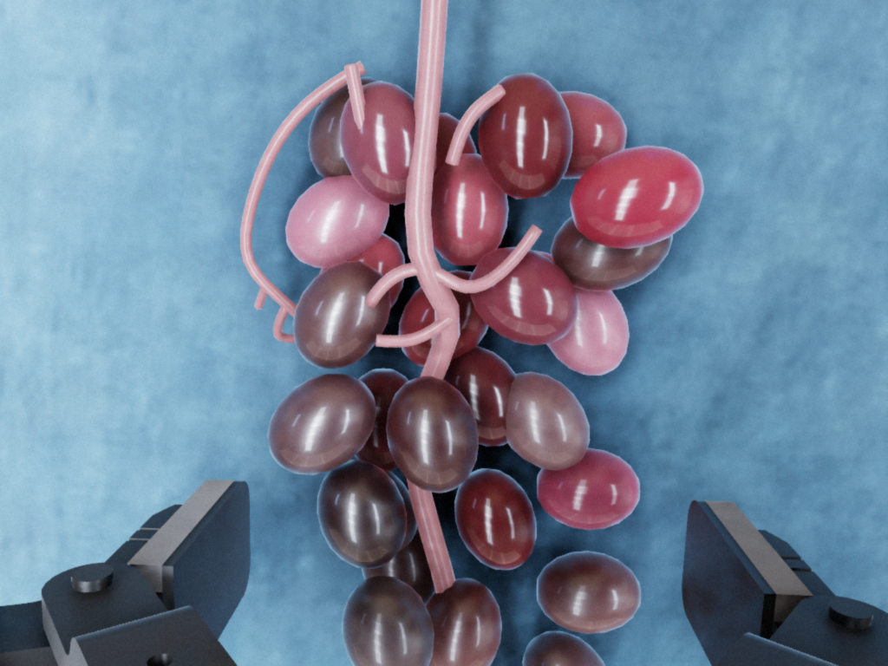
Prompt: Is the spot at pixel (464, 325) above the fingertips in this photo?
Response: yes

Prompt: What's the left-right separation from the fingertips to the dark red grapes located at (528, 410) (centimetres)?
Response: right: 1.2 cm

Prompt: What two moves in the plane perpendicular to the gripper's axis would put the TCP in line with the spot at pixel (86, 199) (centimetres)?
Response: left: 8.2 cm and up: 6.2 cm

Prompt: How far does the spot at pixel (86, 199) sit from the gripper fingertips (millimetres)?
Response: 106 mm

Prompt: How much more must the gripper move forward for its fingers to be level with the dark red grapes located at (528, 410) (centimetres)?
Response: 0.7 cm

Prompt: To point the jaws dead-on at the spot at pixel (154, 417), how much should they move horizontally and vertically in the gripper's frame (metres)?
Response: left: 0.070 m and up: 0.014 m

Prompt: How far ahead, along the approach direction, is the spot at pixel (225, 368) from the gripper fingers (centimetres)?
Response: 2.7 cm

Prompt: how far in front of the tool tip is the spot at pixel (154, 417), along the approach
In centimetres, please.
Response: 2.7 cm

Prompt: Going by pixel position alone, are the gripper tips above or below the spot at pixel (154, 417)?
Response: below

